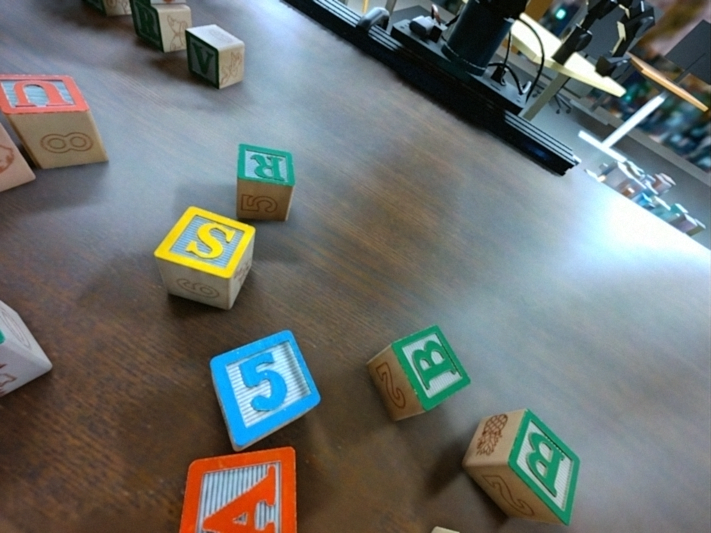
**Which of these is closer to the viewer: the spot at pixel (x=210, y=343) or the spot at pixel (x=495, y=217)?**
The spot at pixel (x=210, y=343)

**Please tell me the depth of the wooden block seen at (x=191, y=261) as seen from the camera. No need to be exact.**
11 cm

**Compute the depth of the number block seen at (x=249, y=389) in camera coordinates. No need to be exact.**
10 cm

**From this vantage point, how far off is the spot at pixel (x=109, y=205)? No need to be exact.**
15 cm

